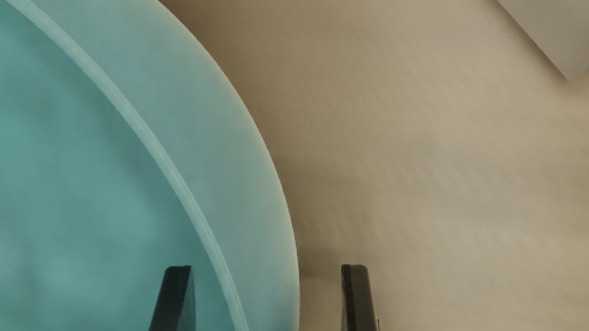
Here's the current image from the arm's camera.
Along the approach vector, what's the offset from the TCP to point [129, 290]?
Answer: 4.1 cm
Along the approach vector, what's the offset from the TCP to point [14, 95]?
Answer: 5.3 cm
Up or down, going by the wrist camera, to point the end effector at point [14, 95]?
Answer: Up
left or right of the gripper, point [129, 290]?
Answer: Left
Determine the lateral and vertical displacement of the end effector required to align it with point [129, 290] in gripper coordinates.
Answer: Left: 4.5 cm, down: 2.3 cm
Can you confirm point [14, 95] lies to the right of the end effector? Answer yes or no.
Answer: No
